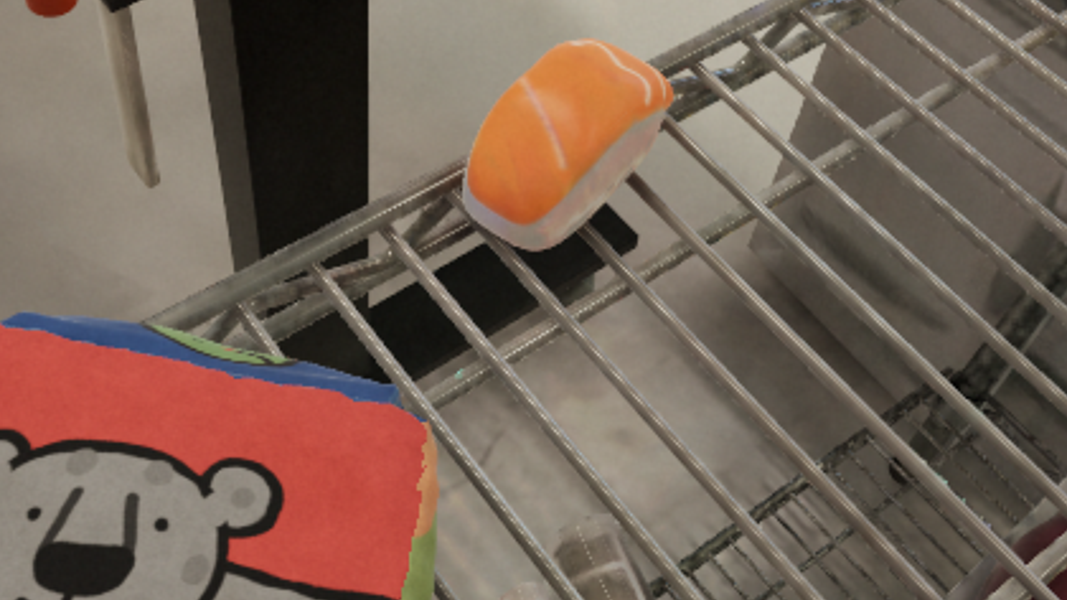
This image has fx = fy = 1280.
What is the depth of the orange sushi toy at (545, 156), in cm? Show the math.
Physical size ≈ 5.6 cm
Opposite edges: (479, 223), (641, 61)
Apparent size = √((641 - 479)² + (223 - 61)²) = 229 px
Depth = focal length × physical size / apparent size = 1280 × 5.6 / 229 = 31.3 cm
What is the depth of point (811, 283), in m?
1.16
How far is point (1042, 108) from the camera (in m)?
0.86
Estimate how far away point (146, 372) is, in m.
0.19
